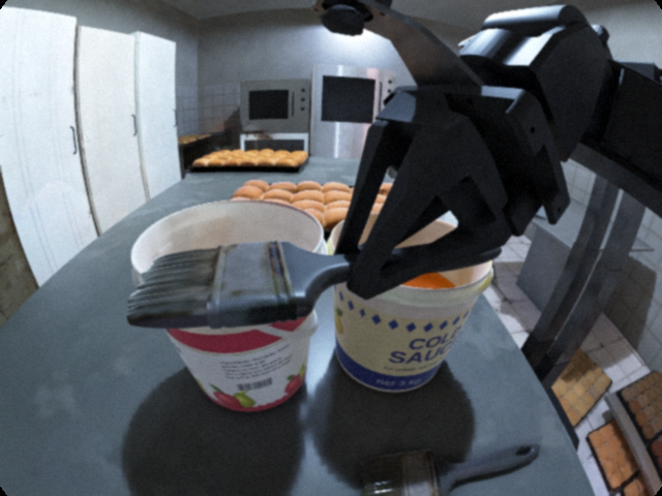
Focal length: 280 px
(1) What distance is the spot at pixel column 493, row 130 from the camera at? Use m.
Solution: 0.096 meters
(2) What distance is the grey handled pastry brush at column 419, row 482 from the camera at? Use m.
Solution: 0.188 meters
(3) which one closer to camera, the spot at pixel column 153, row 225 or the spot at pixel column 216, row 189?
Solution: the spot at pixel column 153, row 225
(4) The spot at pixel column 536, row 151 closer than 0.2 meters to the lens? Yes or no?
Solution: yes
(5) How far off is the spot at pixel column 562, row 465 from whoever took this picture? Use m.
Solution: 0.172 meters
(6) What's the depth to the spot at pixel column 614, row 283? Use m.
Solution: 0.423 meters
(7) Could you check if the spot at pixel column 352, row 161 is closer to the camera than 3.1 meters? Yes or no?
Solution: yes
